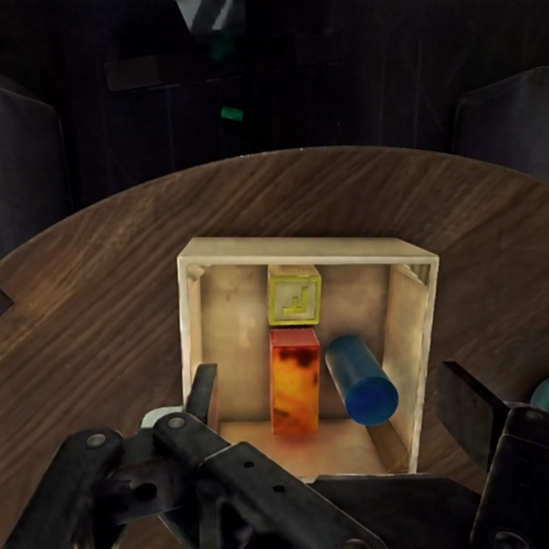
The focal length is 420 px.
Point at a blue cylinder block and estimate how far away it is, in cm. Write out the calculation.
Pixel: (377, 396)
Edges: (338, 391), (382, 369)
Span in the image = sqrt((382 - 338)^2 + (391 - 369)^2) = 49 px
True span ≈ 2.8 cm
Depth = focal length * true span / span in the image = 420 * 2.8 / 49 = 24.0 cm
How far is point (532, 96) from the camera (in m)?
0.939
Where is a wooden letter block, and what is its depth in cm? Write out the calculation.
Pixel: (297, 299)
Edges: (267, 294), (320, 294)
Span in the image = 320 - 267 = 53 px
True span ≈ 3.1 cm
Depth = focal length * true span / span in the image = 420 * 3.1 / 53 = 24.6 cm
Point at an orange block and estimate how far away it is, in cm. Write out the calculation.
Pixel: (302, 377)
Edges: (294, 328), (295, 433)
Span in the image = sqrt((295 - 294)^2 + (433 - 328)^2) = 105 px
True span ≈ 6.5 cm
Depth = focal length * true span / span in the image = 420 * 6.5 / 105 = 26.0 cm
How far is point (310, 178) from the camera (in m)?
0.260
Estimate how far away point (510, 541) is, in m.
0.068
